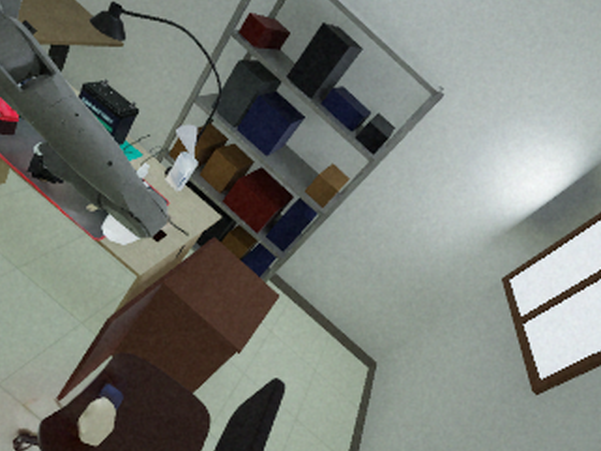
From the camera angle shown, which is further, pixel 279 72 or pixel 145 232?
pixel 279 72

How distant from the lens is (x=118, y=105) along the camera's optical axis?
1.57m

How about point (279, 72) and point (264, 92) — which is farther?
point (264, 92)

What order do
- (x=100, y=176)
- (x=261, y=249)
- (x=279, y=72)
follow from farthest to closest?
(x=261, y=249) > (x=279, y=72) > (x=100, y=176)

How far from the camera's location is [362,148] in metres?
1.98

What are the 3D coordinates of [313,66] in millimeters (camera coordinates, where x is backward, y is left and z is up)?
(-1929, -59, 787)

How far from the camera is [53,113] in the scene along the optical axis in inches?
30.99

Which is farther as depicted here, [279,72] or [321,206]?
[321,206]

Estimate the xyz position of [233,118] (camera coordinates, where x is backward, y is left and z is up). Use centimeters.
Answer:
(-219.4, 38.9, 60.4)

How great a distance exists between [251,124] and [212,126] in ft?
1.70

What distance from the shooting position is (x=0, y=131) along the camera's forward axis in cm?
136.2

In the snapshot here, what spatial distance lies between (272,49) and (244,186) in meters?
0.79

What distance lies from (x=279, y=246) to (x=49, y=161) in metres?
1.49

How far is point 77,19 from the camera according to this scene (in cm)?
240.7

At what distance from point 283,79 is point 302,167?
60.3cm

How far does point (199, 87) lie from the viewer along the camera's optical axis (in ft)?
6.94

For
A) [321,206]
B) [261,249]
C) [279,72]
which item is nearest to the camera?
[279,72]

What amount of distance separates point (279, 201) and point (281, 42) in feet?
3.02

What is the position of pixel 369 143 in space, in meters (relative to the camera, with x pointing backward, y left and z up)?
(-2.002, -0.352, 0.424)

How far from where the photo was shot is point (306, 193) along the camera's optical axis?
2219 mm

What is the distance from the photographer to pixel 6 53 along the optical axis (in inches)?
29.40

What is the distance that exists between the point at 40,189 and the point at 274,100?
1302 mm

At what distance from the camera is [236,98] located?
7.025 ft
